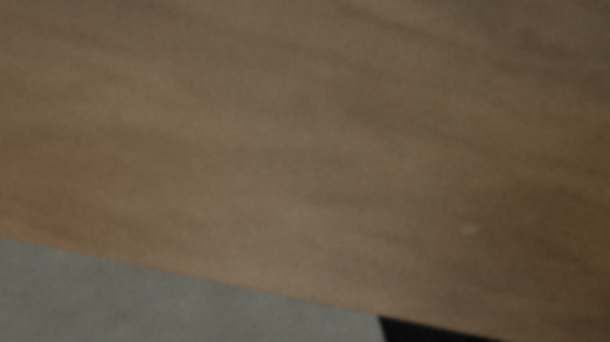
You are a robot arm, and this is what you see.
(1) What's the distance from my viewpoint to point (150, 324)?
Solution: 177.4 cm
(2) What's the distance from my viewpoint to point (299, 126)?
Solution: 45.5 cm
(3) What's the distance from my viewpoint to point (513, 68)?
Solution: 45.6 cm
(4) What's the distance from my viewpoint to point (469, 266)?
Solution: 53.2 cm
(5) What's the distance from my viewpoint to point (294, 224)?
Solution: 49.1 cm
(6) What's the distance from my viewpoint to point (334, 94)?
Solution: 44.7 cm
